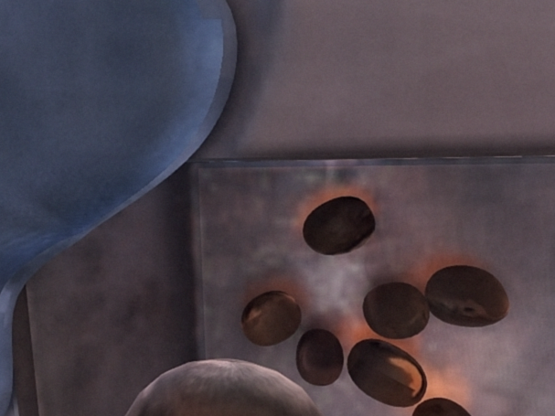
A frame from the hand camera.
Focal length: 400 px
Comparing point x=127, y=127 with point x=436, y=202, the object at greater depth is point x=436, y=202.
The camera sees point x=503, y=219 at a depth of 12.5 in.
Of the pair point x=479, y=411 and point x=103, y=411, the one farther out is point x=479, y=411.
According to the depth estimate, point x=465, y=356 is 13.3 in from the camera.
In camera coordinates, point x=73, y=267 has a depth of 6.7 in.
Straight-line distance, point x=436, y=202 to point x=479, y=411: 6.6 in.
